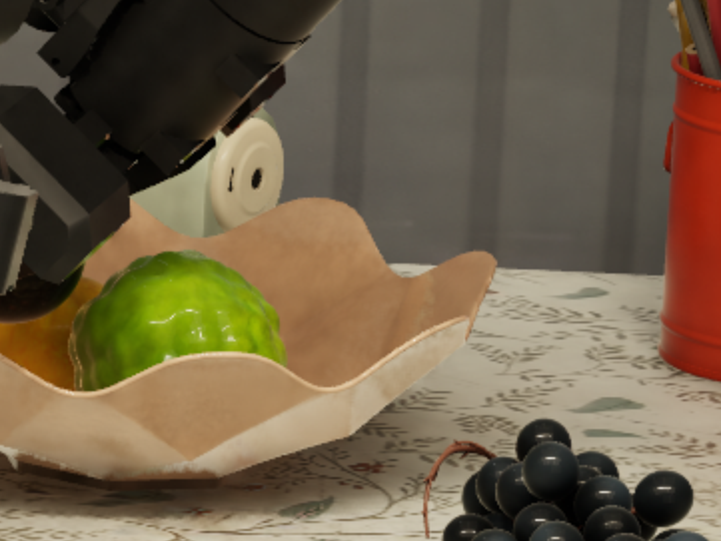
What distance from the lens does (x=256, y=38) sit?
191.1cm

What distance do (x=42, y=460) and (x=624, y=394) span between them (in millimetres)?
270

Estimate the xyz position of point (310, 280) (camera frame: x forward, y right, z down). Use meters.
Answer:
(2.121, -0.018, 0.004)

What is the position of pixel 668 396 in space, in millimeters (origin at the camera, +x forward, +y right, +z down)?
(2164, 115, 47)

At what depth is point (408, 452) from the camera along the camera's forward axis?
2.073 metres

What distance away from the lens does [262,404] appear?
6.380 ft

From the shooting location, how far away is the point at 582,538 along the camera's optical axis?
180.4cm

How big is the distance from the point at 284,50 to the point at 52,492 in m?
0.188

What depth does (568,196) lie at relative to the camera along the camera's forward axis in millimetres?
2387

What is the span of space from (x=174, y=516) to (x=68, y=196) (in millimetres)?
151

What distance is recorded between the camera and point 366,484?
2.030m

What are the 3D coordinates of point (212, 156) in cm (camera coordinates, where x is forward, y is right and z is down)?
(219.0, -5.6, -4.3)

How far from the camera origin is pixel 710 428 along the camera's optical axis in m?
2.123

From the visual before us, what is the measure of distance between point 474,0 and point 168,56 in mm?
465

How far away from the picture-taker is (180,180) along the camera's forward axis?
2.194 m

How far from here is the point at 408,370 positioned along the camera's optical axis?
199.1 centimetres

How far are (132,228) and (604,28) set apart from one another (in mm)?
303
